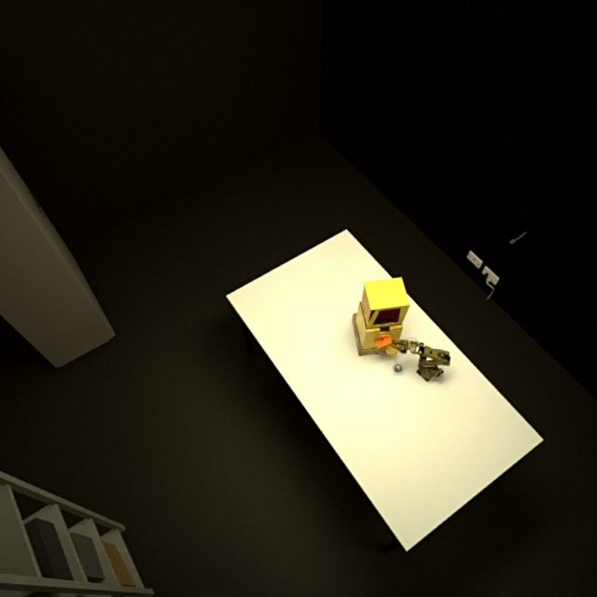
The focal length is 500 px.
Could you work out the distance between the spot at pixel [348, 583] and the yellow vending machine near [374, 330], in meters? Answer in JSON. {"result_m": 1.49}
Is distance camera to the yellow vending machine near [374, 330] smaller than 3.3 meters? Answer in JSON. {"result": true}
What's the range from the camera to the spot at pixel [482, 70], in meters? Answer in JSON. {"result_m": 2.84}
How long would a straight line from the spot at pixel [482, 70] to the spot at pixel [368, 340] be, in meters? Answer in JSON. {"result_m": 1.68}
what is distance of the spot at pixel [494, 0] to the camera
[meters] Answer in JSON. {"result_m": 2.57}
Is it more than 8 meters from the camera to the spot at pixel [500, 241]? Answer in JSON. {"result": false}
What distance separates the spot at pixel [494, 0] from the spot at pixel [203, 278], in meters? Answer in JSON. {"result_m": 2.62}
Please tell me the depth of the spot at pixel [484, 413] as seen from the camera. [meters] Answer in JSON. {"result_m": 2.57}
